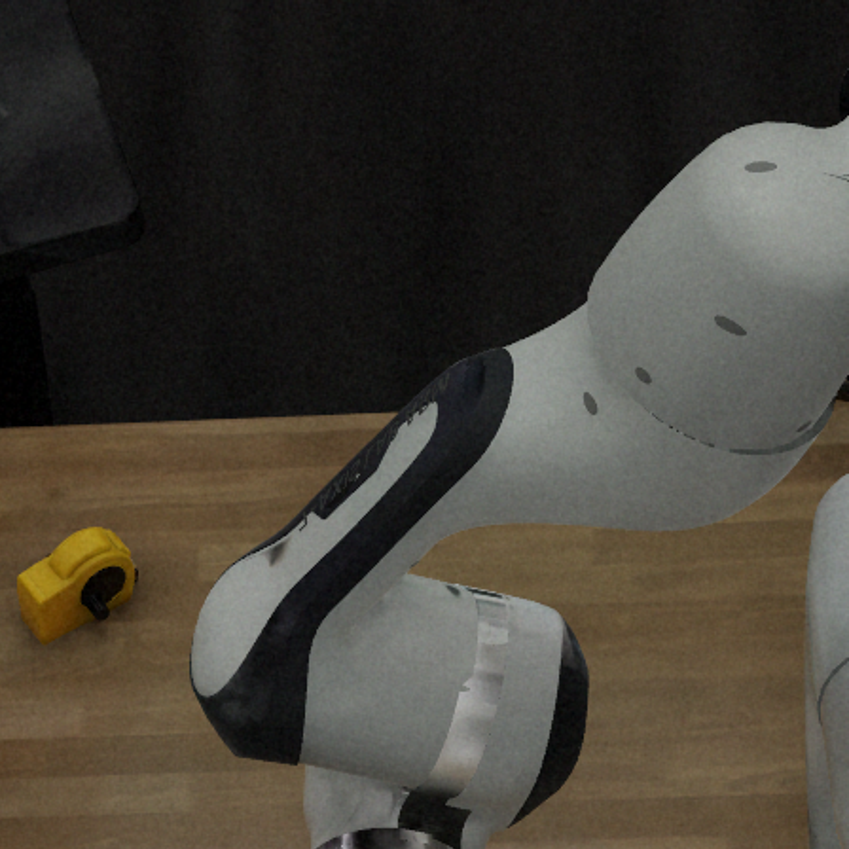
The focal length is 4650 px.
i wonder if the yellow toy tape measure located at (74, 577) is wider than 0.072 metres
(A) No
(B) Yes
A
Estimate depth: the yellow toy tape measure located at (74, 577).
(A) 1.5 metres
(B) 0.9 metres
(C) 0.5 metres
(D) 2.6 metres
D
